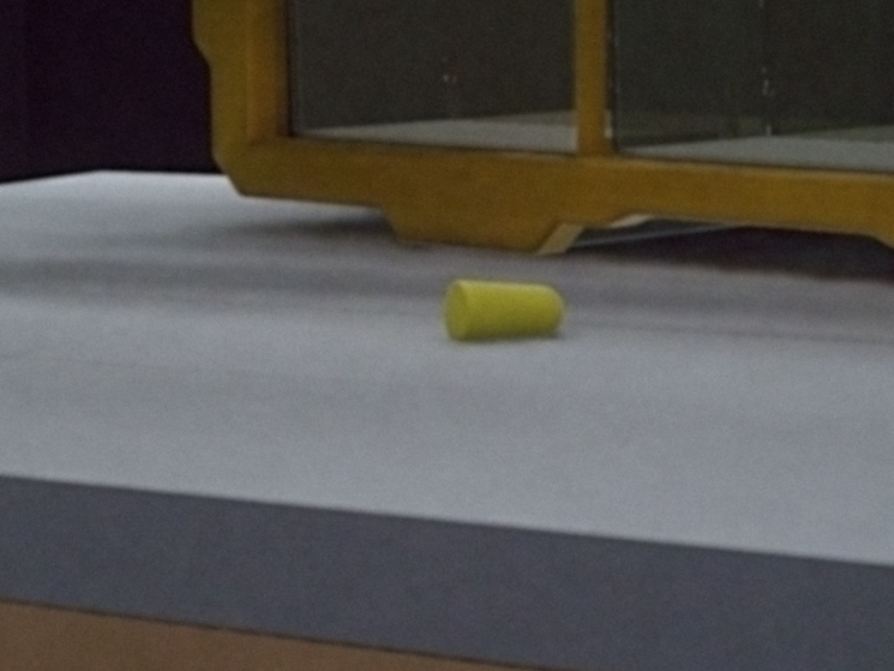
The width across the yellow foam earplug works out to 1.1 cm.
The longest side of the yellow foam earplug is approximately 2.5 cm.
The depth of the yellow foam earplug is 61.0 cm.
